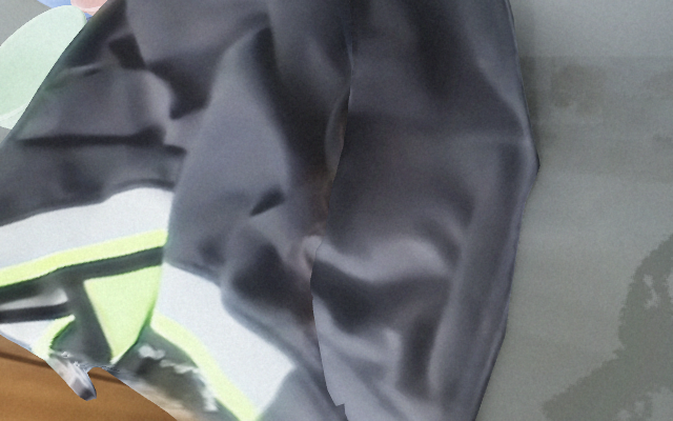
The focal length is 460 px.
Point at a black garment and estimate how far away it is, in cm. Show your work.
Pixel: (379, 268)
Endpoints: (330, 196), (521, 223)
Span in the image = sqrt((521 - 330)^2 + (223 - 196)^2) = 193 px
Physical span ≈ 11.2 cm
Distance = focal length * physical span / span in the image = 460 * 11.2 / 193 = 26.7 cm
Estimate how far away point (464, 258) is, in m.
0.245
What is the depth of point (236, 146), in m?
0.294
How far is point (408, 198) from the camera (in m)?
0.264
